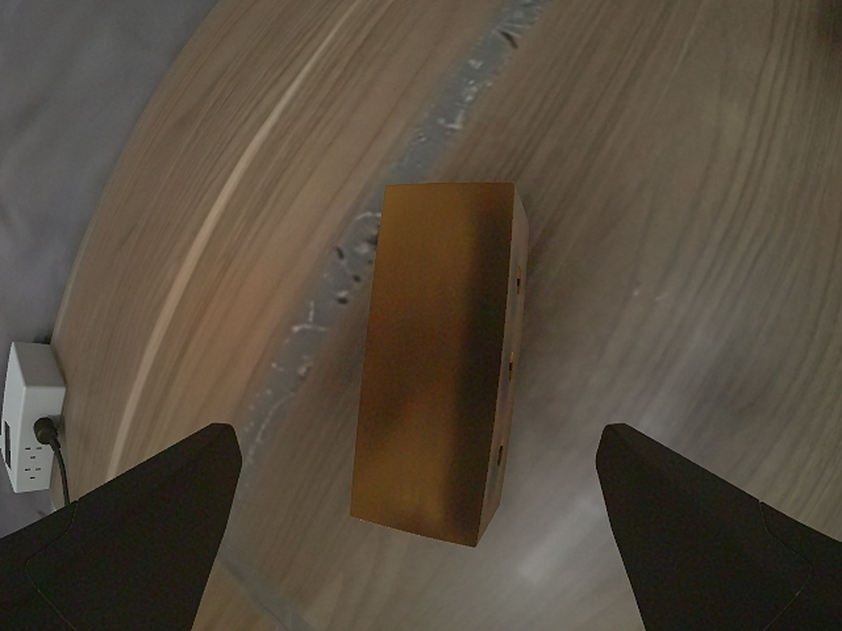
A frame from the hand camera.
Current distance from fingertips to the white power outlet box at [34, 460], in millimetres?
approx. 422 mm
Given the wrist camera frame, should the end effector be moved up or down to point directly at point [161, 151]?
up
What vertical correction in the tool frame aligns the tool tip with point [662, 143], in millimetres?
66 mm up
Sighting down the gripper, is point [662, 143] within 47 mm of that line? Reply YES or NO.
NO
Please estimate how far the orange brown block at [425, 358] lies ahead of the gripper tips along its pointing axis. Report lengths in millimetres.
approx. 40 mm
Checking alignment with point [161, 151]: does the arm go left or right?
left
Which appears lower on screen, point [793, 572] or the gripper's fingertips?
point [793, 572]
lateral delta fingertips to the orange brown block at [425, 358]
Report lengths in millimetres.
2 mm right
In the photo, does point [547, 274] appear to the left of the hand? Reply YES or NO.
NO
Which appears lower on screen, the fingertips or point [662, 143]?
the fingertips
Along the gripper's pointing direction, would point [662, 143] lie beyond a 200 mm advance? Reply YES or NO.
NO
